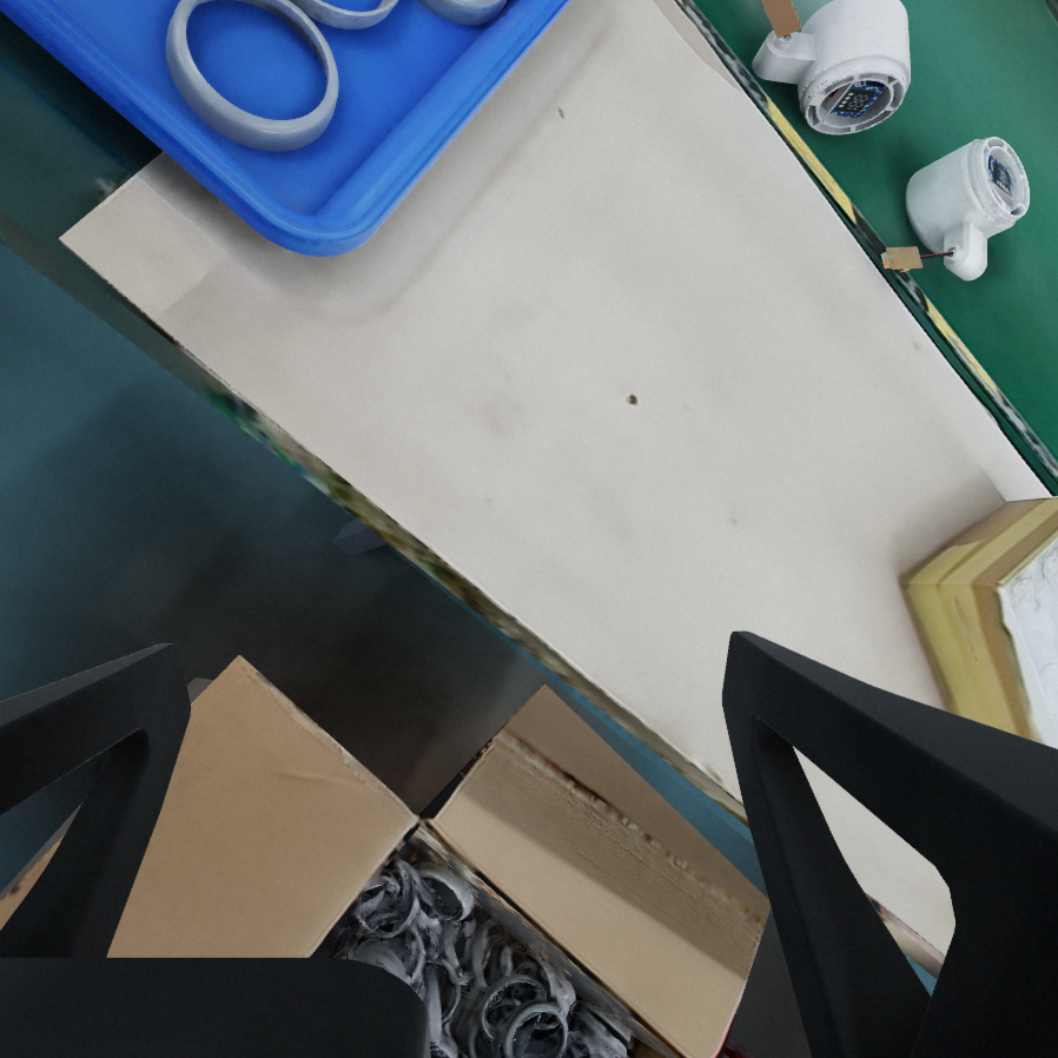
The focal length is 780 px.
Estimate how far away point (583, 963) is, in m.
0.621
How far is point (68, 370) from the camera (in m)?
0.891
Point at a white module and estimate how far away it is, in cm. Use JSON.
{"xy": [834, 48], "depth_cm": 42.2}
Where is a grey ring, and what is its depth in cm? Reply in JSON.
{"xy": [334, 18], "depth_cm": 29.8}
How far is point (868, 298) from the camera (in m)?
0.463
